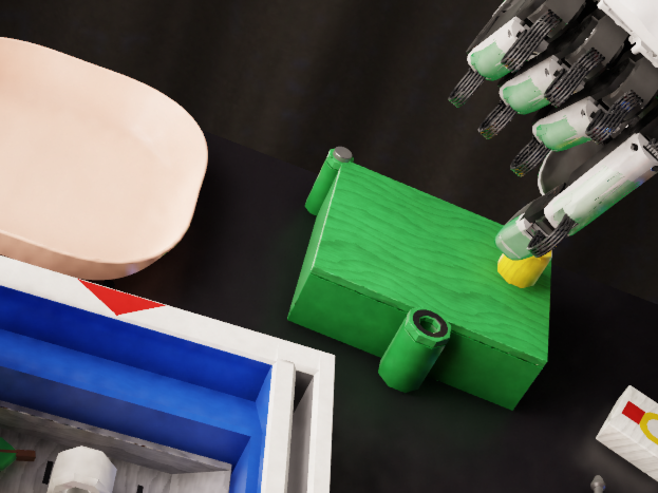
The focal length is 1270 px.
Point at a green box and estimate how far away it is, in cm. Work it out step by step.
Location: (480, 324)
Edges: (310, 239), (548, 355)
Apparent size = sqrt((548 - 310)^2 + (355 - 239)^2) = 265 px
Real size: about 11.4 cm
Distance from the camera = focal length * real size / apparent size = 1270 * 11.4 / 265 = 54.6 cm
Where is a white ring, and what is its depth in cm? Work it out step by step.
Location: (88, 473)
Edges: (51, 473), (112, 489)
Apparent size = sqrt((112 - 51)^2 + (489 - 473)^2) = 63 px
Real size: about 2.0 cm
Distance from the camera = focal length * real size / apparent size = 1270 * 2.0 / 63 = 40.3 cm
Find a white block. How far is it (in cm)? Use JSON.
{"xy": [630, 424], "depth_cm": 56.2}
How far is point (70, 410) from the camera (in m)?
0.435
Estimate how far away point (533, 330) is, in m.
0.550
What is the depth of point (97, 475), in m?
0.410
